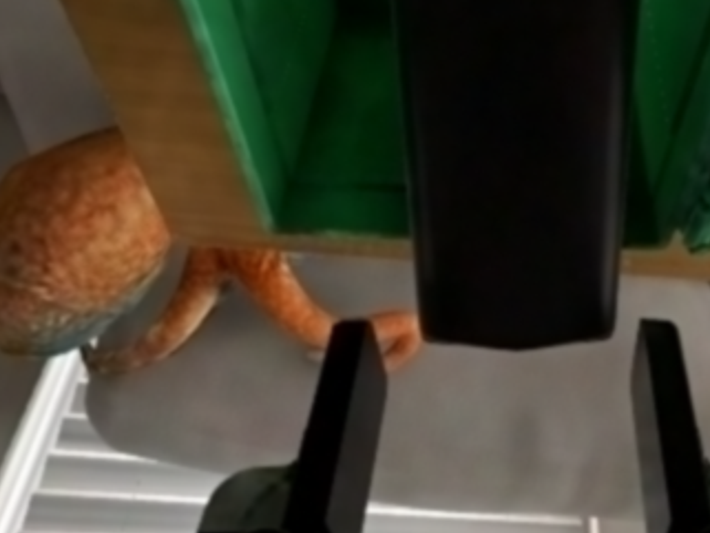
The range from the camera to the point at 394,14 is 10.5cm.
The z-distance from the camera to the point at 251,270 is 81.1cm.
Seen from the camera, the point at 202,447 lies at a depth of 100.3cm.
Of the point at 421,162 and the point at 136,315, the camera is closer to the point at 421,162.
